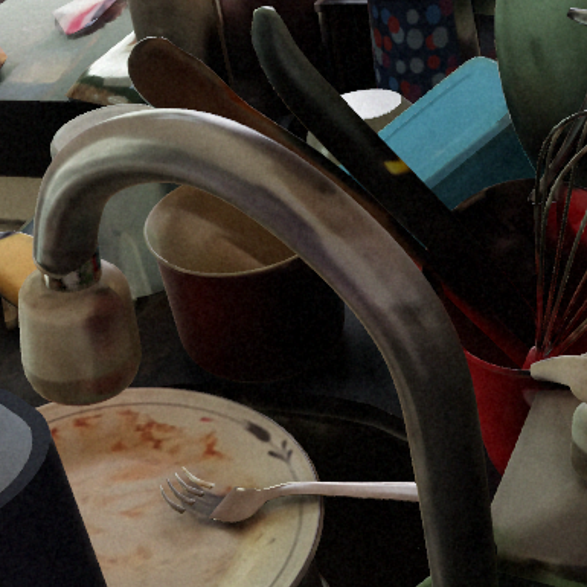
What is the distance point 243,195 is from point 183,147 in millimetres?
27

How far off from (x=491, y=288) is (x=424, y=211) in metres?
0.07

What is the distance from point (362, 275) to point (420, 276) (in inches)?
0.82

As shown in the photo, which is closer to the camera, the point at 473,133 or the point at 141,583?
the point at 141,583

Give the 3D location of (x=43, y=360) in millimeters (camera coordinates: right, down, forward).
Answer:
(-104, 28, 447)

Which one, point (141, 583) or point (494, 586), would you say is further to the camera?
point (141, 583)

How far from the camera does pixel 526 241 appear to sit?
658mm

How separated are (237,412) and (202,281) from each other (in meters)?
0.09

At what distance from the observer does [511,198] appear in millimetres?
639

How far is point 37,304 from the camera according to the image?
1.438 feet

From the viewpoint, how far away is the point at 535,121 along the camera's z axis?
0.69m

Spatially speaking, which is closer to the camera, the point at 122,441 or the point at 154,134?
the point at 154,134

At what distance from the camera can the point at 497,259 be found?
0.66 metres

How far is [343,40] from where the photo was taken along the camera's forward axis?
1.08m

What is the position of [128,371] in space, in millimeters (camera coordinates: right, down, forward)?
(-71, 33, 463)

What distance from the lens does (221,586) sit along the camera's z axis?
1.870 feet

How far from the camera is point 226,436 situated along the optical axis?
66.3cm

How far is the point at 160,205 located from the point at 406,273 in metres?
0.46

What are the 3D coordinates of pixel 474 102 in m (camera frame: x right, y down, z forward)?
(0.132, -0.139, 0.763)

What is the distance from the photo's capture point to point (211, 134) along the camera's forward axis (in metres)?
0.34

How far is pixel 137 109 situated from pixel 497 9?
1.046 ft

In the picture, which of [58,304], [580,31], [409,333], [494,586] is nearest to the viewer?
[409,333]

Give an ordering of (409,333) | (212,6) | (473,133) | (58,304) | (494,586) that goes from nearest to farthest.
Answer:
(409,333)
(494,586)
(58,304)
(473,133)
(212,6)
